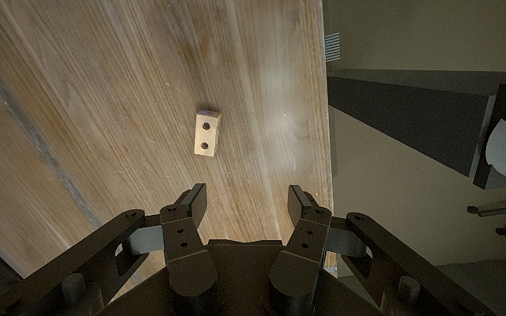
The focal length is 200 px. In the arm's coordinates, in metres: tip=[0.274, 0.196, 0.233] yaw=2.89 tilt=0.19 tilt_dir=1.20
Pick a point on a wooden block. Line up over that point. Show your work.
Wooden block: pixel (209, 142)
Going straight down, the gripper lands at: (252, 129)
Gap right in the image ≈ -0.061 m
Gap up in the image ≈ -0.013 m
Image right, in the arm's axes = (cos(yaw), sin(yaw)) = (cos(2.89), sin(2.89)) = (-0.969, 0.249)
Image up, in the arm's axes = (-sin(yaw), cos(yaw)) = (-0.249, -0.969)
Move = gap right × image right + gap up × image up = -0.061 × (-0.969, 0.249) + (-0.013) × (-0.249, -0.969) = (0.062, -0.003) m
Target = tip + move = (0.274, 0.196) + (0.062, -0.003) = (0.336, 0.193) m
Length of the move = √(0.062² + (-0.003)²) = 0.062 m
Lined up before moving (within 0.02 m)? 0.062 ≥ 0.02, so no
